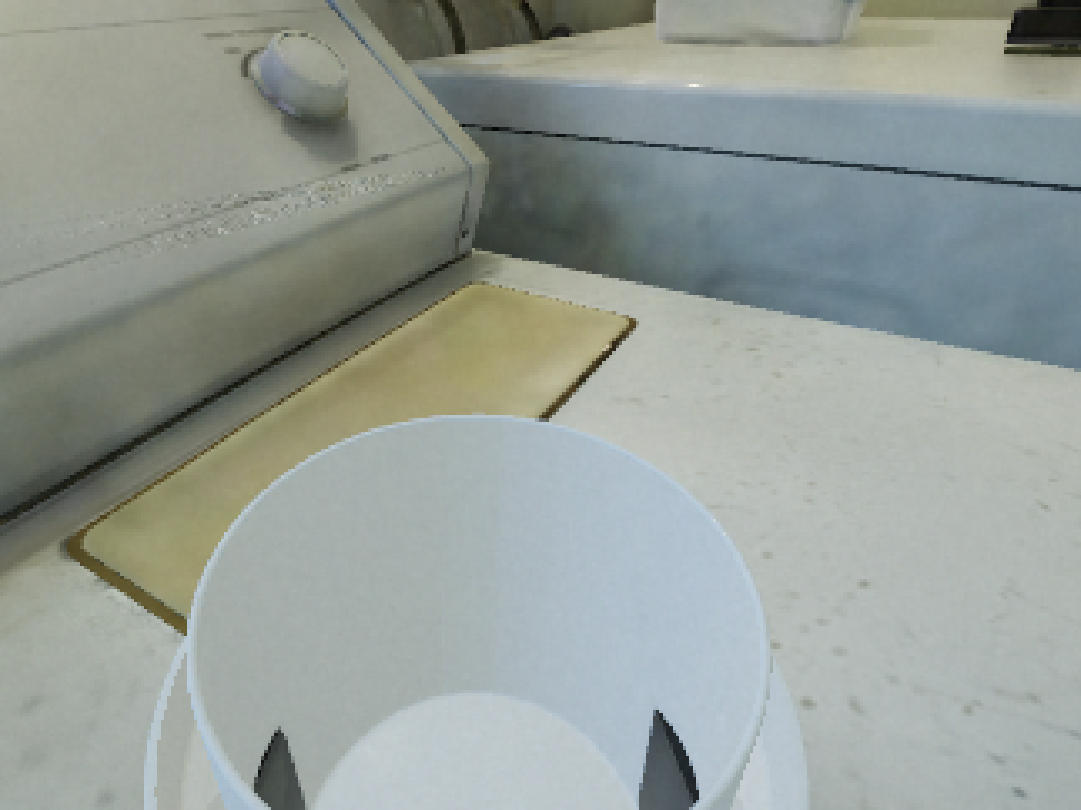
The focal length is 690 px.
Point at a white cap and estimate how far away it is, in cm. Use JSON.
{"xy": [343, 597], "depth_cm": 10.3}
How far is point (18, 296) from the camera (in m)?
0.200
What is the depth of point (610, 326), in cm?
31.1
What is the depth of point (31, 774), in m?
0.147
